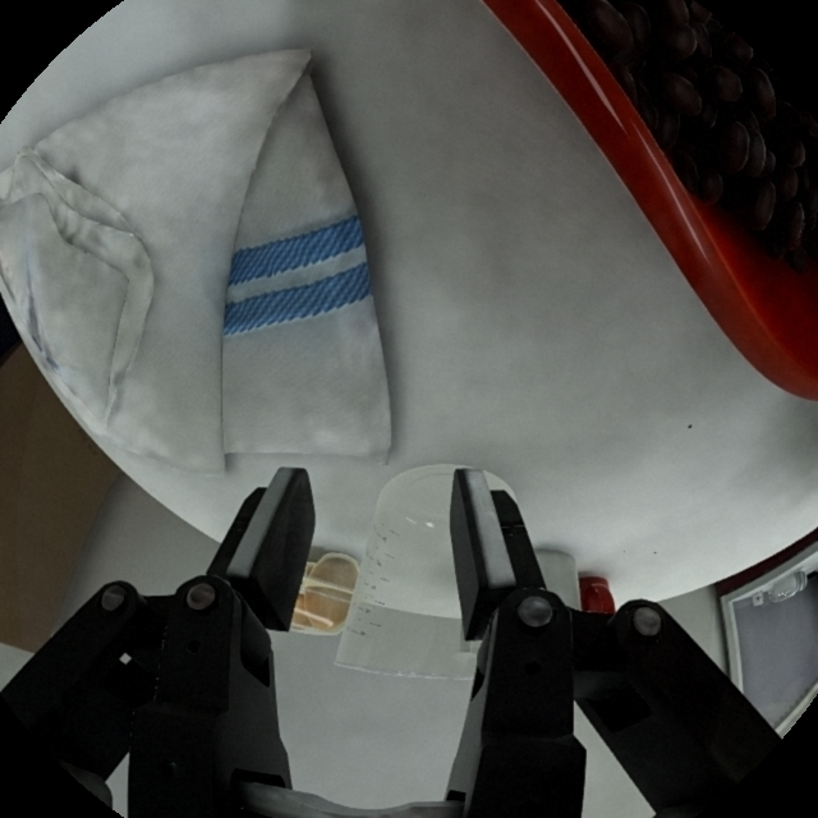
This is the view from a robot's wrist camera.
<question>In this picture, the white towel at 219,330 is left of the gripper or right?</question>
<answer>Confirmed: left.</answer>
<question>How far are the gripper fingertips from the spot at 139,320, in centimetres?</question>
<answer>I estimate 10.8 cm.</answer>
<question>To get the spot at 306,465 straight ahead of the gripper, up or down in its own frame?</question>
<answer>In the tool frame, pointing straight at the spot at 306,465 requires the gripper to move down.</answer>
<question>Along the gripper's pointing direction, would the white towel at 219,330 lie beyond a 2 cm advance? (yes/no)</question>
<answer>Yes</answer>
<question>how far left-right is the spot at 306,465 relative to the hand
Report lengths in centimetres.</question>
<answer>Looks like 4.3 cm to the left.</answer>
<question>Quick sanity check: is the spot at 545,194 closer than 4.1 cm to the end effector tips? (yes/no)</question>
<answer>No</answer>
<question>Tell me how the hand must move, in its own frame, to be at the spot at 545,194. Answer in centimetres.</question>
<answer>Go 4.0 cm to the right, 7.6 cm up and 1.3 cm forward.</answer>
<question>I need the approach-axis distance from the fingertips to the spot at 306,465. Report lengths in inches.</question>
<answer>About 2.4 in, forward only.</answer>
